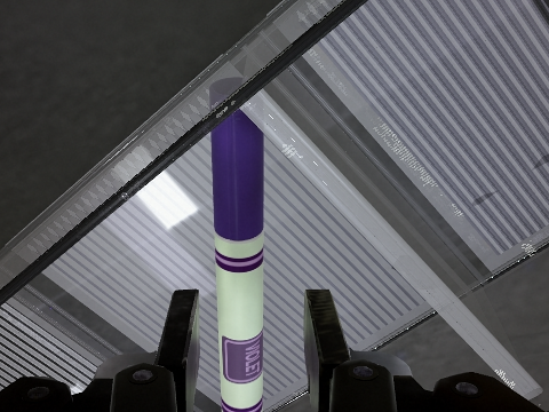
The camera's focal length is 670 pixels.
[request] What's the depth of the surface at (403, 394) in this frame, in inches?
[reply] 5.2
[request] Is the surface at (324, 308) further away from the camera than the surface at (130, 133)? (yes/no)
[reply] No.
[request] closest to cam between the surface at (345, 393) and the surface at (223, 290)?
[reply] surface at (345, 393)
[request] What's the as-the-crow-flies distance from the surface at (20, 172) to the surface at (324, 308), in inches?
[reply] 4.0
